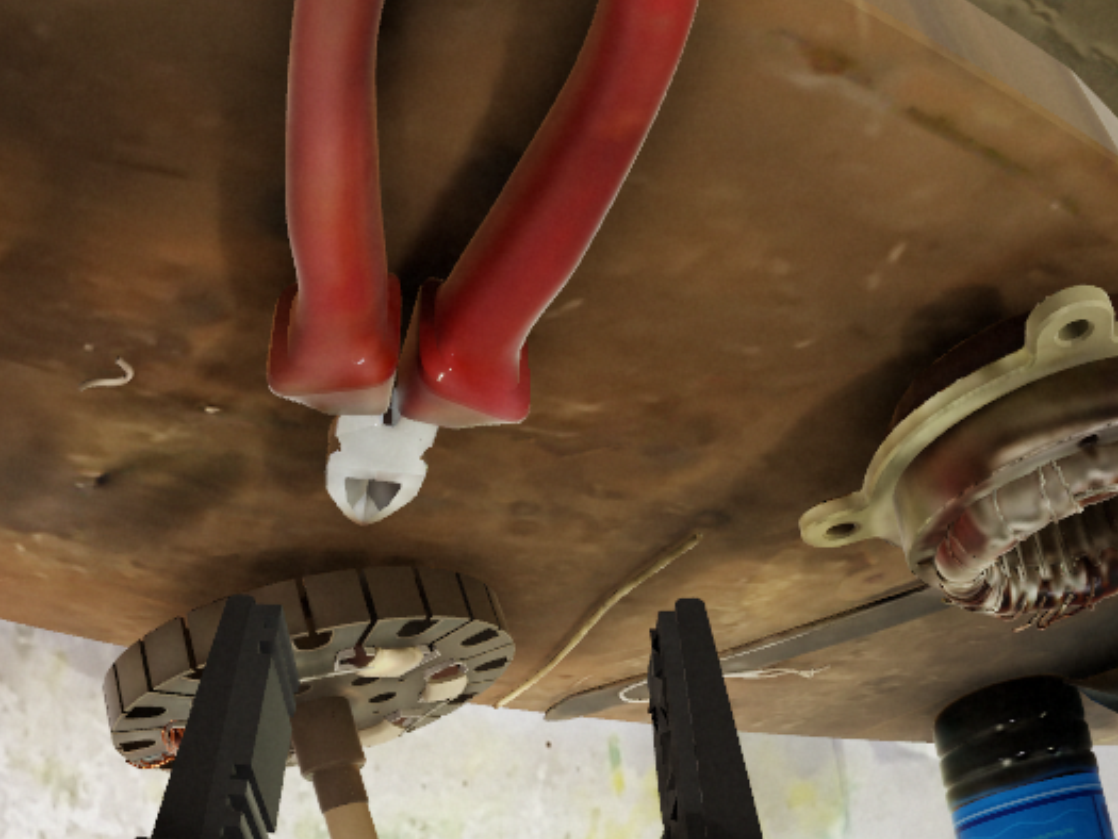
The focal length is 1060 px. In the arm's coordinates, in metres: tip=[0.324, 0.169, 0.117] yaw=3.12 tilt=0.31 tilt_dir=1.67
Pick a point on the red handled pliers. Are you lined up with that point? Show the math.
Red handled pliers: at (346, 318)
Where the gripper would land: (458, 166)
Offset right in the image ≈ -0.021 m
Offset up in the image ≈ -0.013 m
Image right, in the arm's axes = (cos(yaw), sin(yaw)) = (cos(3.12), sin(3.12)) = (-1.000, 0.022)
Image up, in the arm's axes = (-sin(yaw), cos(yaw)) = (-0.022, -1.000)
Move = offset right × image right + offset up × image up = -0.021 × (-1.000, 0.022) + (-0.013) × (-0.022, -1.000) = (0.021, 0.013) m
Goal = tip + move = (0.324, 0.169) + (0.021, 0.013) = (0.345, 0.182) m
Length of the move = √(0.021² + 0.013²) = 0.025 m
Lined up (within 0.02 m)? 0.025 ≥ 0.02, so no
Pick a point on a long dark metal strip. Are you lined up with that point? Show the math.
Long dark metal strip: at (771, 646)
Where the gripper would land: (458, 166)
Offset right in the image ≈ 0.107 m
Offset up in the image ≈ -0.241 m
Image right, in the arm's axes = (cos(yaw), sin(yaw)) = (cos(3.12), sin(3.12)) = (-1.000, 0.022)
Image up, in the arm's axes = (-sin(yaw), cos(yaw)) = (-0.022, -1.000)
Move = offset right × image right + offset up × image up = 0.107 × (-1.000, 0.022) + (-0.241) × (-0.022, -1.000) = (-0.102, 0.243) m
Goal = tip + move = (0.324, 0.169) + (-0.102, 0.243) = (0.222, 0.412) m
Length of the move = √((-0.102)² + 0.243²) = 0.264 m
Lined up (within 0.02 m)? 0.264 ≥ 0.02, so no
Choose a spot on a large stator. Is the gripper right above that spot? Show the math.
Large stator: at (1004, 452)
Where the gripper would land: (458, 166)
Offset right in the image ≈ 0.114 m
Offset up in the image ≈ -0.053 m
Image right, in the arm's axes = (cos(yaw), sin(yaw)) = (cos(3.12), sin(3.12)) = (-1.000, 0.022)
Image up, in the arm's axes = (-sin(yaw), cos(yaw)) = (-0.022, -1.000)
Move = offset right × image right + offset up × image up = 0.114 × (-1.000, 0.022) + (-0.053) × (-0.022, -1.000) = (-0.113, 0.056) m
Goal = tip + move = (0.324, 0.169) + (-0.113, 0.056) = (0.211, 0.225) m
Length of the move = √((-0.113)² + 0.056²) = 0.126 m
Lined up (within 0.02 m)? 0.126 ≥ 0.02, so no
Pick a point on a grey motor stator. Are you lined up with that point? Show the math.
Grey motor stator: at (403, 637)
Where the gripper would land: (458, 166)
Offset right in the image ≈ -0.022 m
Offset up in the image ≈ -0.151 m
Image right, in the arm's axes = (cos(yaw), sin(yaw)) = (cos(3.12), sin(3.12)) = (-1.000, 0.022)
Image up, in the arm's axes = (-sin(yaw), cos(yaw)) = (-0.022, -1.000)
Move = offset right × image right + offset up × image up = -0.022 × (-1.000, 0.022) + (-0.151) × (-0.022, -1.000) = (0.025, 0.151) m
Goal = tip + move = (0.324, 0.169) + (0.025, 0.151) = (0.349, 0.320) m
Length of the move = √(0.025² + 0.151²) = 0.153 m
Lined up (within 0.02 m)? 0.153 ≥ 0.02, so no
